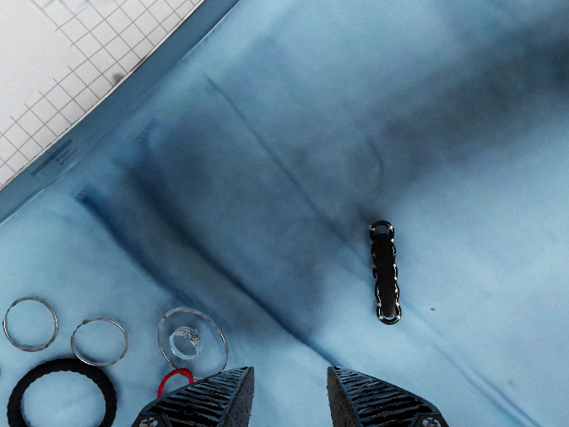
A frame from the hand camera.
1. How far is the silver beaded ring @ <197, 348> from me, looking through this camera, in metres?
Around 0.205 metres
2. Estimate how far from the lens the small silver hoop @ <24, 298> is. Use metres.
Around 0.202 metres
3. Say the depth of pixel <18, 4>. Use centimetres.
Around 17.8 centimetres
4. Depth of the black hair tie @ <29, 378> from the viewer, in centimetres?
Around 20.1 centimetres
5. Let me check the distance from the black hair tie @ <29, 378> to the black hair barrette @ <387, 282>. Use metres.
Around 0.197 metres
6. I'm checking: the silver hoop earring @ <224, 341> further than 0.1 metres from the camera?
Yes
